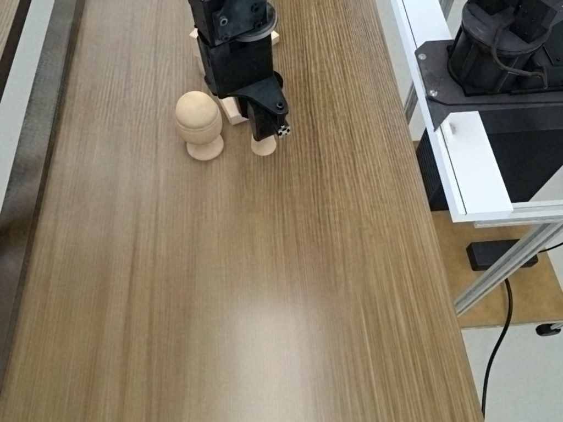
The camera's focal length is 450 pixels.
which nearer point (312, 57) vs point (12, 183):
point (12, 183)
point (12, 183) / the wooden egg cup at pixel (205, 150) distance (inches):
8.4
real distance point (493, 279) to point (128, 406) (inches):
21.9
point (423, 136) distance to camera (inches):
42.0
